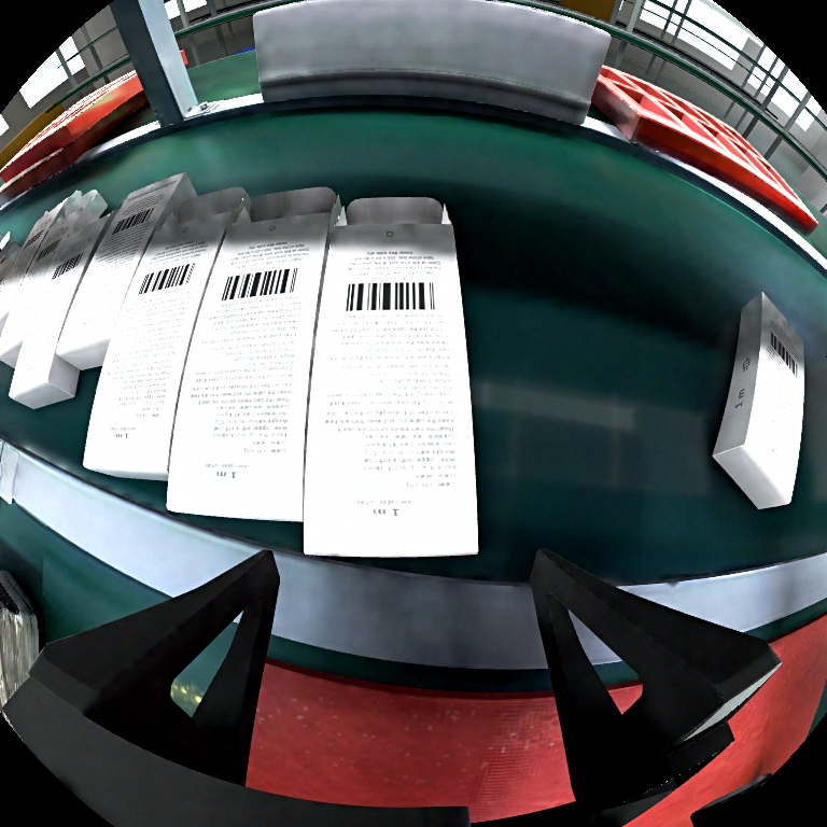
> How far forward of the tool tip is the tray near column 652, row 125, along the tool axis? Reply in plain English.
About 21.4 cm.
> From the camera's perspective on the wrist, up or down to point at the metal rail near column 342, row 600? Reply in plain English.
Go down.
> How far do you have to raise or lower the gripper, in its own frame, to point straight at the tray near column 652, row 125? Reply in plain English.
Go 28.7 cm up.
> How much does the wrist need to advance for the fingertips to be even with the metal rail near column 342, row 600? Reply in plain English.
Approx. 1.5 cm.
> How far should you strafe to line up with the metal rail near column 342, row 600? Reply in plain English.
About 2.6 cm left, I think.
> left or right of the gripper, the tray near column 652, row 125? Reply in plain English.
Should be right.
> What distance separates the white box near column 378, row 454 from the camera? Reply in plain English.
About 12.6 cm from the camera.
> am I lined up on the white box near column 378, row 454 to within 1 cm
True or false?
false
